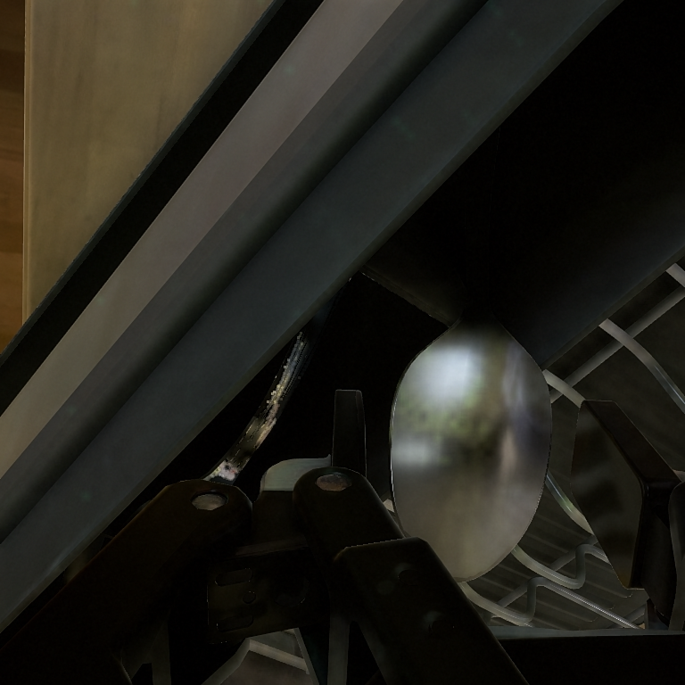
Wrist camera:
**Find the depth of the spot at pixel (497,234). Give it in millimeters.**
190 millimeters

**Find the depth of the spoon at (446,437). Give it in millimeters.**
156 millimeters

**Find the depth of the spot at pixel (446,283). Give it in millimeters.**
183 millimeters

